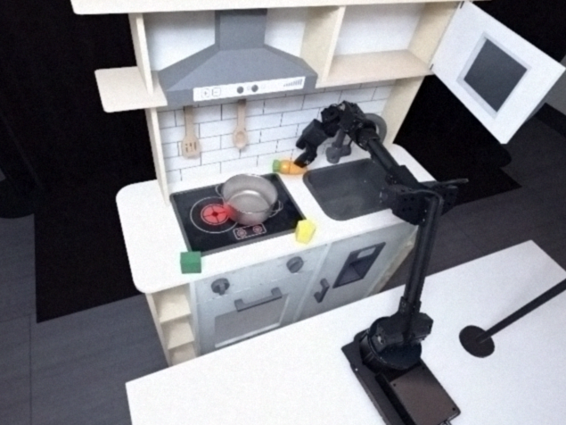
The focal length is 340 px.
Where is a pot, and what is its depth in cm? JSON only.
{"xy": [241, 206], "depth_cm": 77.3}
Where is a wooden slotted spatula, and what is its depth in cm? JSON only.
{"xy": [193, 138], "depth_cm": 70.9}
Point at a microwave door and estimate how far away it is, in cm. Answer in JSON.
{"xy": [496, 89], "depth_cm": 56.0}
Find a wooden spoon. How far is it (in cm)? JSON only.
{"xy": [237, 140], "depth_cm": 75.7}
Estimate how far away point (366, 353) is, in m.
0.67
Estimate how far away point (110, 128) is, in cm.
138.3
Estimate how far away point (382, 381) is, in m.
0.65
